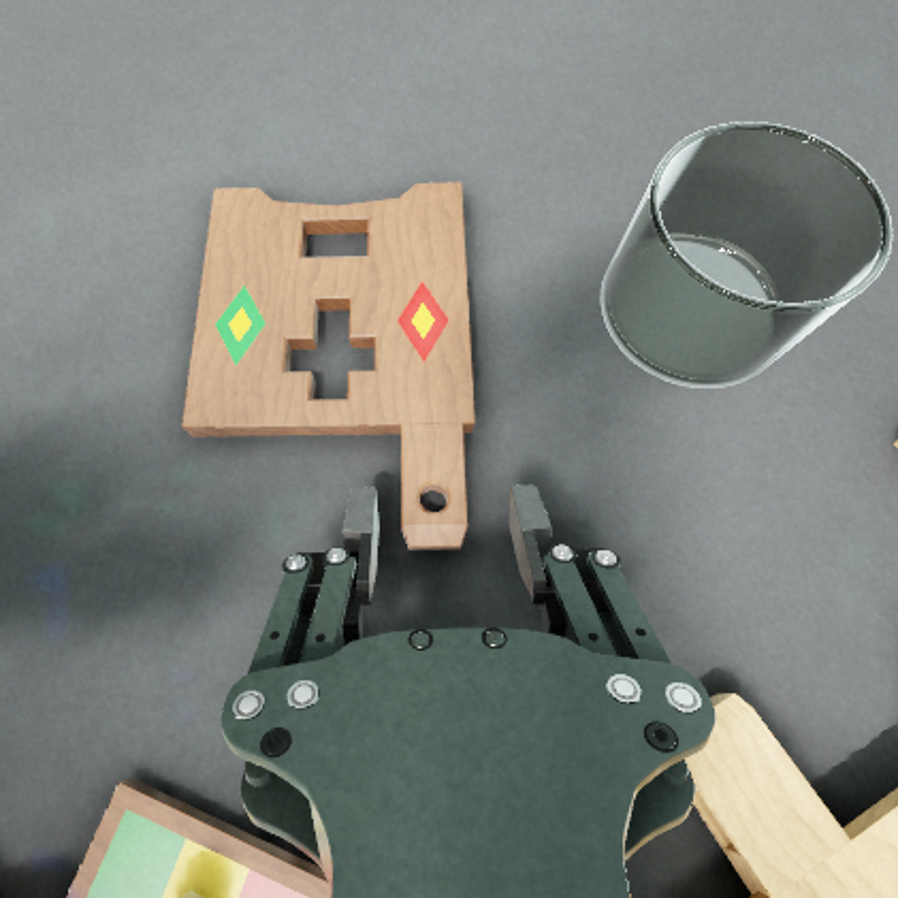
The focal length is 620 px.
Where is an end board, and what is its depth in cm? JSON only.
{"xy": [248, 353], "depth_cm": 21.4}
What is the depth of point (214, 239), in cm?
23.3
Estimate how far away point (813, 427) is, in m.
0.208
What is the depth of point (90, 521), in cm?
20.5
